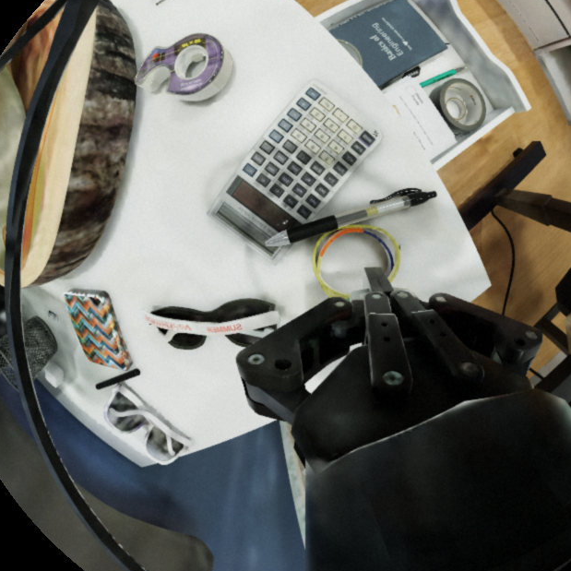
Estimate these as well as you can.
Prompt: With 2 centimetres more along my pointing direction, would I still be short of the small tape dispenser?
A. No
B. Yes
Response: B. Yes

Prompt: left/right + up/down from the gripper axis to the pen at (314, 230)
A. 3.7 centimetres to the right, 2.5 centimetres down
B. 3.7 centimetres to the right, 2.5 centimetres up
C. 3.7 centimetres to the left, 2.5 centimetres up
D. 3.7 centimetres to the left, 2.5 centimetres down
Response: C. 3.7 centimetres to the left, 2.5 centimetres up

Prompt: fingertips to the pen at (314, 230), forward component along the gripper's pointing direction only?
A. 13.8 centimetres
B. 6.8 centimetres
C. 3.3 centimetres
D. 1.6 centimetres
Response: C. 3.3 centimetres

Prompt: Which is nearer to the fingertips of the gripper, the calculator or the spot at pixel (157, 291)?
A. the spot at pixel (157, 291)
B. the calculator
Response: B. the calculator

